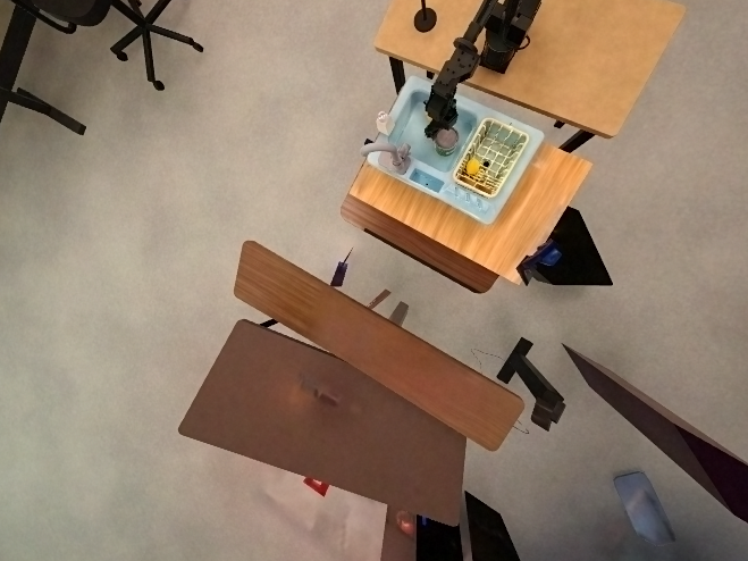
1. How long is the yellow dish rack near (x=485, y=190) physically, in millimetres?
187 millimetres.
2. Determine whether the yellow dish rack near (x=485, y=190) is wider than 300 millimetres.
No.
